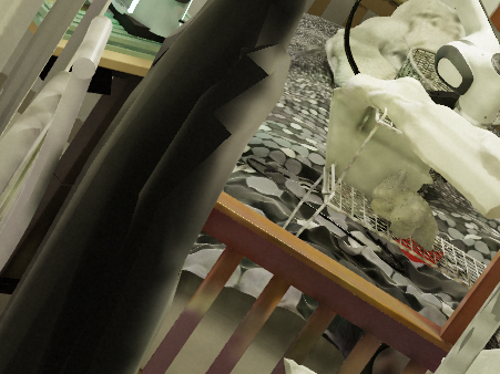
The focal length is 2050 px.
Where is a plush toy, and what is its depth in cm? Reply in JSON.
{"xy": [387, 195], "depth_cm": 404.6}
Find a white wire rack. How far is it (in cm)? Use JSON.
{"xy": [326, 196], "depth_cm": 391.4}
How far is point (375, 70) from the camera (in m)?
5.185
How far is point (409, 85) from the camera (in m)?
3.940
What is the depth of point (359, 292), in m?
3.701
